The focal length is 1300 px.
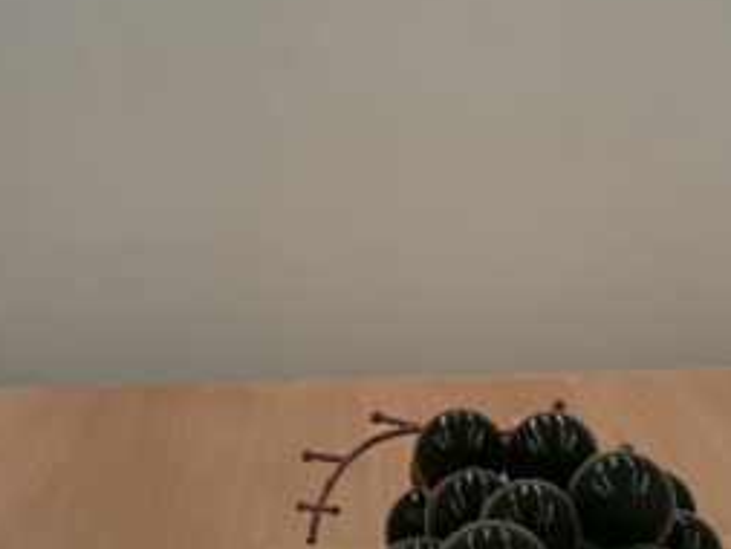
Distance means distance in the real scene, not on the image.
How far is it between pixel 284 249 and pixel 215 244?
27 millimetres

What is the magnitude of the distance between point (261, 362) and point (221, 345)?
0.69 inches

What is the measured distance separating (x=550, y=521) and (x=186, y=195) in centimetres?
29.7

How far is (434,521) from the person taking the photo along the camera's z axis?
28.4 cm

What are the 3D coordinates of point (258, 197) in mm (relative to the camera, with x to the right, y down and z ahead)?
(-41, -31, 523)

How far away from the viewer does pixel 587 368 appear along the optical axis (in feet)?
1.78

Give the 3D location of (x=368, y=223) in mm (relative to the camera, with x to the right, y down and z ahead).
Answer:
(2, -20, 526)

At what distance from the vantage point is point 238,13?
50.6 cm

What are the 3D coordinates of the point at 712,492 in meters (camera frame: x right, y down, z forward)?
(0.112, 0.071, 0.416)

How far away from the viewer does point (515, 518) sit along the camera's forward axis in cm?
25.7

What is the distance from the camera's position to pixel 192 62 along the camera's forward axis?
0.51 meters

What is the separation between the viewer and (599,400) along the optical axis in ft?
1.66

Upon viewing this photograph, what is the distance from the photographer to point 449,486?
286 millimetres

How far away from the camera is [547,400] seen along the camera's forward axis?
1.666ft

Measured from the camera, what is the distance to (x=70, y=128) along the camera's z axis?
20.28 inches
